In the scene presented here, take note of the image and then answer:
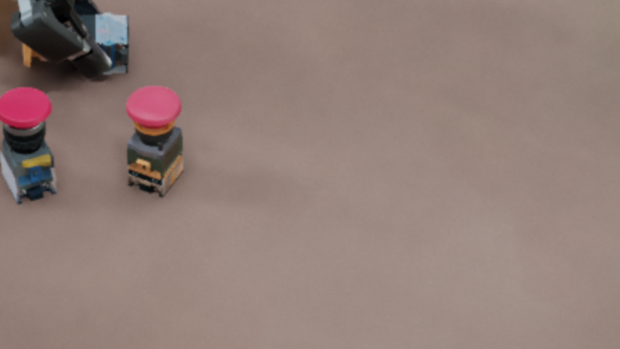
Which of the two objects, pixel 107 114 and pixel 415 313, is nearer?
pixel 415 313

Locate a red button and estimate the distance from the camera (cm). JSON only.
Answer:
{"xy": [155, 147], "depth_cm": 162.3}

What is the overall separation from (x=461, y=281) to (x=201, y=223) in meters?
0.19

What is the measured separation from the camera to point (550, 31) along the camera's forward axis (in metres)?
1.79

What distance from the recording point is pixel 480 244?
162.0 cm

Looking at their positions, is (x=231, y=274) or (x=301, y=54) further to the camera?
(x=301, y=54)

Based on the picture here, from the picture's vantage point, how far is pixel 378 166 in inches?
65.94

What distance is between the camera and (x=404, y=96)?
5.682 ft

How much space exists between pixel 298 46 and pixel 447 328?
1.016ft

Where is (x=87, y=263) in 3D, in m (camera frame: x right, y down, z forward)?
(-0.154, 0.062, 1.596)

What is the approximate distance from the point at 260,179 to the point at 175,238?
0.09 meters

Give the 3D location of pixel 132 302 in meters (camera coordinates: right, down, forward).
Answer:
(-0.121, 0.087, 1.570)

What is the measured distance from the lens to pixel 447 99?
1.73 m

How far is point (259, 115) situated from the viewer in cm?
171.2

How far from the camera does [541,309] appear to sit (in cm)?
157.6

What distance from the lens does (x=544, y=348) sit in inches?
61.01

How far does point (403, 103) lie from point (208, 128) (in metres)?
0.15
